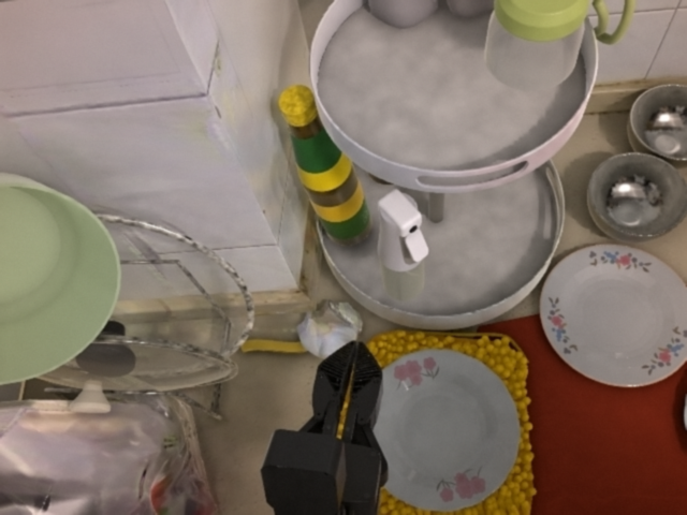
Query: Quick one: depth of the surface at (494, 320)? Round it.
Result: Roughly 78cm from the viewpoint.
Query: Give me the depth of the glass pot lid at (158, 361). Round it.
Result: About 60cm from the camera.
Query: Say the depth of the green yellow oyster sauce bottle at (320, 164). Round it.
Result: Looks like 66cm.
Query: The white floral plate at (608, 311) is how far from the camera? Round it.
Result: It's about 76cm away.
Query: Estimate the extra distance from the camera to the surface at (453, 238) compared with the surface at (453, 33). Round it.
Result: Roughly 20cm.
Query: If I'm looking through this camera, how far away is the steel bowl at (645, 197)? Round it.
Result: About 81cm from the camera.
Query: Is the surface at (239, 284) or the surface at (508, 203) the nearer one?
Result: The surface at (239, 284) is closest.
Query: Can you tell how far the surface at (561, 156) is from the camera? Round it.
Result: 86cm.
